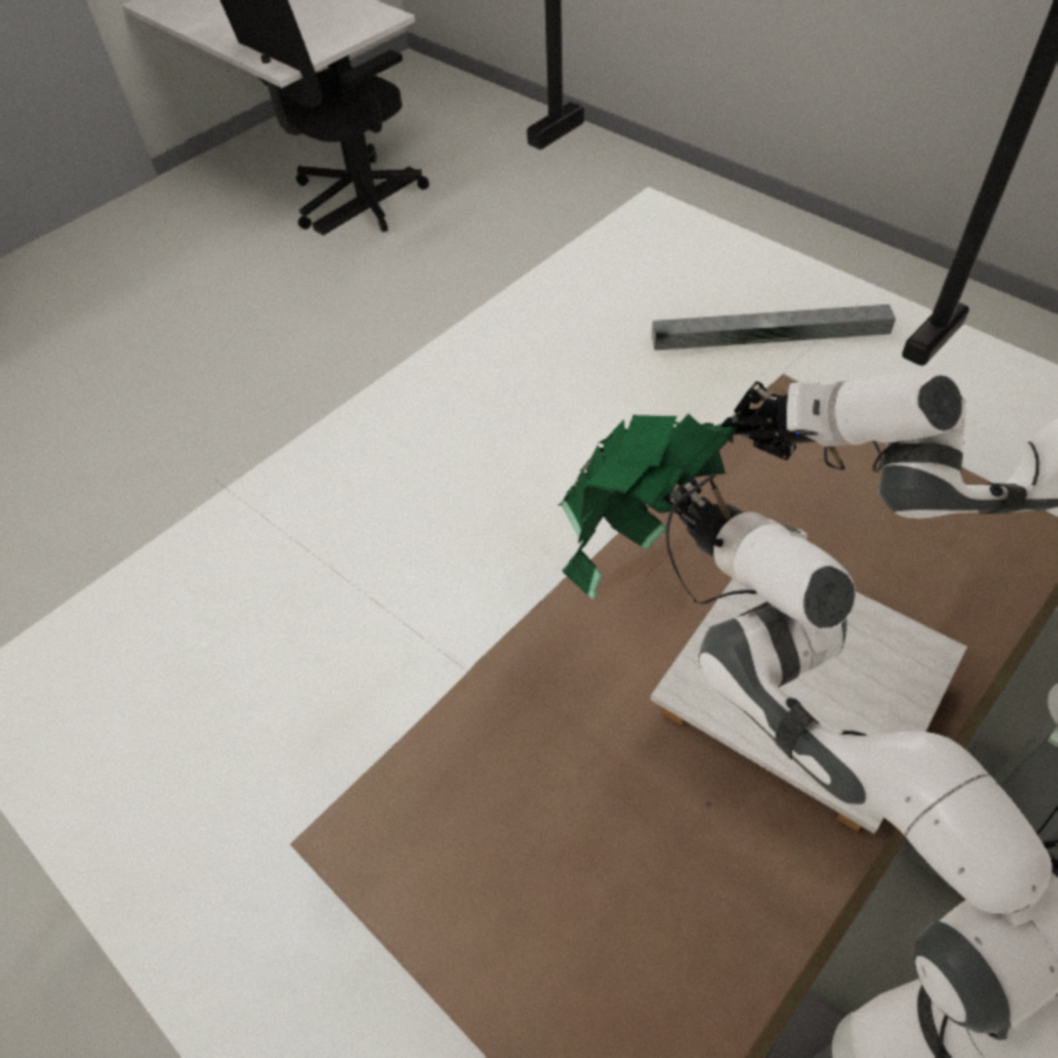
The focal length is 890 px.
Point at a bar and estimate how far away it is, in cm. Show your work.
Pixel: (885, 320)
Opposite edges: (651, 335), (895, 318)
Size in the image = sqrt((895 - 651)^2 + (335 - 318)^2) = 245 px
Real size: about 62.6 cm
Distance = focal length * real size / size in the image = 890 * 62.6 / 245 = 227.4 cm
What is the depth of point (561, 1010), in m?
1.41
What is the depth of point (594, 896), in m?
1.51
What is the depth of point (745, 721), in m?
1.60
